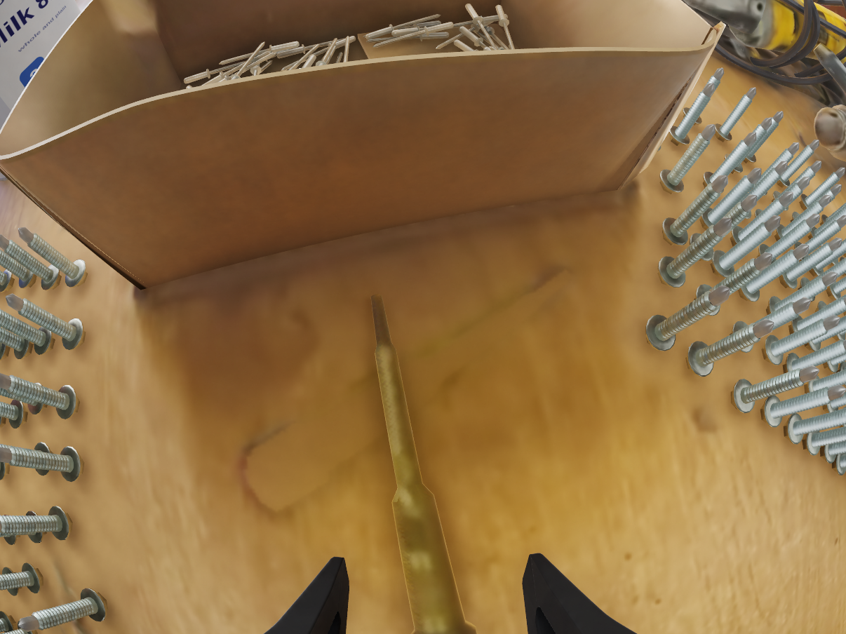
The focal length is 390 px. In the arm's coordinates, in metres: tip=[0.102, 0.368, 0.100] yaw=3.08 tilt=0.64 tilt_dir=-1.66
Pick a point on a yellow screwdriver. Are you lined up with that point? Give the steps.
Yellow screwdriver: pixel (414, 533)
Where the gripper would land if it went straight down: (434, 562)
Offset right in the image ≈ -0.006 m
Offset up in the image ≈ 0.012 m
Image right, in the arm's axes = (cos(yaw), sin(yaw)) = (cos(3.08), sin(3.08)) = (-0.998, 0.062)
Image up, in the arm's axes = (-sin(yaw), cos(yaw)) = (-0.062, -0.998)
Move = offset right * image right + offset up * image up = -0.006 * (-0.998, 0.062) + 0.012 * (-0.062, -0.998) = (0.005, -0.012) m
Goal = tip + move = (0.102, 0.368) + (0.005, -0.012) = (0.107, 0.356) m
Distance to move = sqrt(0.005^2 + (-0.012)^2) = 0.013 m
Lined up (within 0.02 m)? 0.013 < 0.02, so yes
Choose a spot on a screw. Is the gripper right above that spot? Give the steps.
Screw: pixel (74, 275)
Where the gripper would land if it went straight down: (434, 562)
Offset right in the image ≈ -0.155 m
Offset up in the image ≈ 0.092 m
Image right, in the arm's axes = (cos(yaw), sin(yaw)) = (cos(3.08), sin(3.08)) = (-0.998, 0.062)
Image up, in the arm's axes = (-sin(yaw), cos(yaw)) = (-0.062, -0.998)
Move = offset right * image right + offset up * image up = -0.155 * (-0.998, 0.062) + 0.092 * (-0.062, -0.998) = (0.149, -0.101) m
Goal = tip + move = (0.102, 0.368) + (0.149, -0.101) = (0.251, 0.267) m
Distance to move = sqrt(0.149^2 + (-0.101)^2) = 0.180 m
Lined up (within 0.02 m)? 0.180 >= 0.02, so no
